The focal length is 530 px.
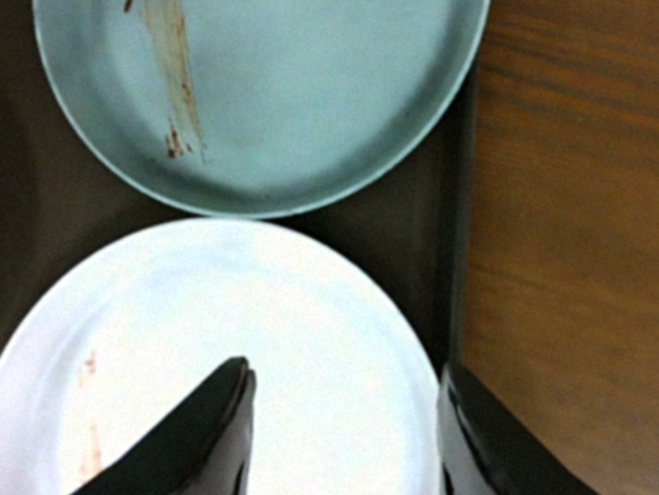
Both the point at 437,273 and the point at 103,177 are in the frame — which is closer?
the point at 437,273

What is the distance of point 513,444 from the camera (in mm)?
65

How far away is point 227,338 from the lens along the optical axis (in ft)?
0.72

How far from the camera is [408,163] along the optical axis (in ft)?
0.72

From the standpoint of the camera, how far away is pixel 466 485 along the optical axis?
0.07m

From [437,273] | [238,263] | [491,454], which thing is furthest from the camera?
[238,263]

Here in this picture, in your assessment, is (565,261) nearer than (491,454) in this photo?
No

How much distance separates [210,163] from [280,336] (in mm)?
81

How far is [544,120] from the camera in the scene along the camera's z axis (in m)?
0.21

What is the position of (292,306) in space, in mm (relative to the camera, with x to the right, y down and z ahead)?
(-15, 25, 218)

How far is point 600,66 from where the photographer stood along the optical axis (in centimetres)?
21.3

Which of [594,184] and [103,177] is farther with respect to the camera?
[103,177]

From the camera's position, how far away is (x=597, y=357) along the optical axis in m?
0.20

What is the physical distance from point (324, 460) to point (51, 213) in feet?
0.54

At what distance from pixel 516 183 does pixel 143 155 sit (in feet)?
0.52

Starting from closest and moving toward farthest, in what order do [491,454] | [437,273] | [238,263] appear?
[491,454] → [437,273] → [238,263]

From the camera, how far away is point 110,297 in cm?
23.2

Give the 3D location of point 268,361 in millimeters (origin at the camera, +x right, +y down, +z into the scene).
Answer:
(-25, 47, 215)

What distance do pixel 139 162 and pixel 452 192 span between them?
13.3 cm

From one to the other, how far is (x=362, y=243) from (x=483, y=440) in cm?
15.5

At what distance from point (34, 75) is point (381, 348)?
207 mm

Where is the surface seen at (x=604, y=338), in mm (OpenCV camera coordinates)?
(106, 35, 201)

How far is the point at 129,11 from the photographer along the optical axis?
23.8cm
